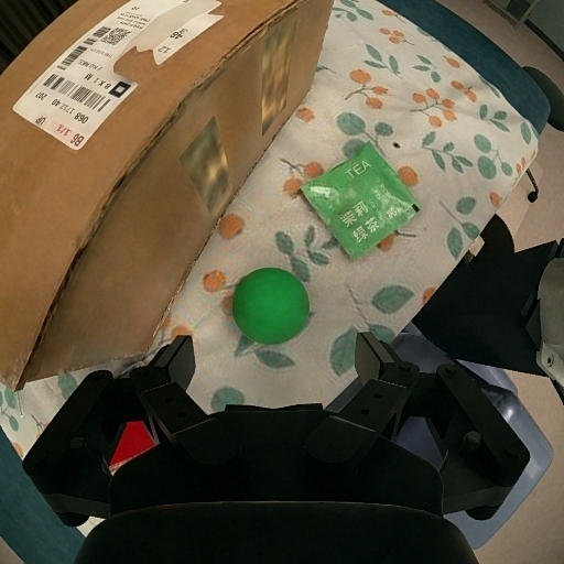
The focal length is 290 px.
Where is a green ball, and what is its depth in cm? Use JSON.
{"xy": [284, 311], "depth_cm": 20.9}
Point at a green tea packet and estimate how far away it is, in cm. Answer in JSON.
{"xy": [349, 199], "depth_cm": 27.1}
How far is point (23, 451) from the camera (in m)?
0.24
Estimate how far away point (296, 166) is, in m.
0.28
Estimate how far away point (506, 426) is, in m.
0.06
